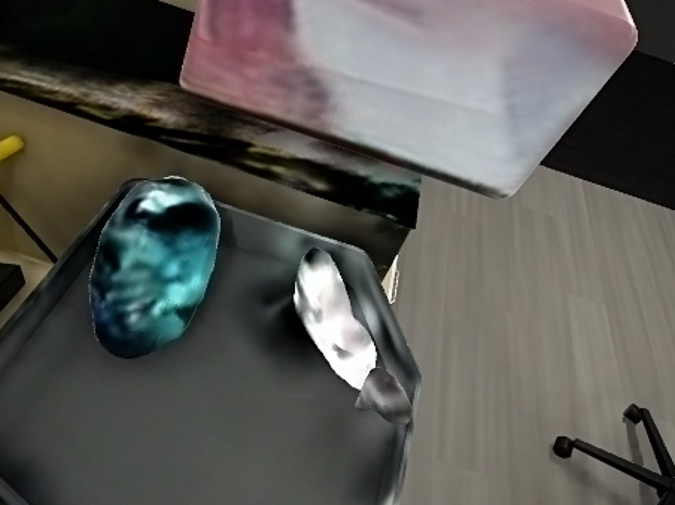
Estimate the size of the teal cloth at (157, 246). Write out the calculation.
Actual size: about 19.0 cm
Opposite edges: (128, 358), (177, 175)
Size in the image = sqrt((177 - 128)^2 + (358 - 175)^2) = 189 px
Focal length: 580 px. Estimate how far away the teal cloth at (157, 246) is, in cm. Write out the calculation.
Depth = focal length * actual size / size in the image = 580 * 19.0 / 189 = 58.3 cm
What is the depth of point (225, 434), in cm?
53.1
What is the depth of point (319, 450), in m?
0.548
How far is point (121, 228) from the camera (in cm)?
54.1
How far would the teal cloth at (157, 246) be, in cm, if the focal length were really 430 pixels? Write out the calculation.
Depth = focal length * actual size / size in the image = 430 * 19.0 / 189 = 43.2 cm
